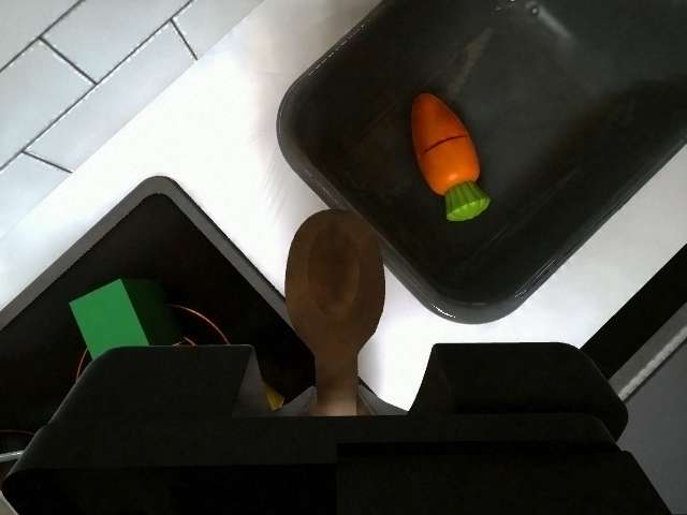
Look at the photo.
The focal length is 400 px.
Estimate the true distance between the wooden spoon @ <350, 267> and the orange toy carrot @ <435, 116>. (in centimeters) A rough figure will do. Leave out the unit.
16
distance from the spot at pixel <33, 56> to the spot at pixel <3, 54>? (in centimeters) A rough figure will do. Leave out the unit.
1
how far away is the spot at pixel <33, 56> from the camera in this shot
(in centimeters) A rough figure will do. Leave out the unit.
17
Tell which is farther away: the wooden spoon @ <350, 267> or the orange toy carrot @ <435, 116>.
orange toy carrot
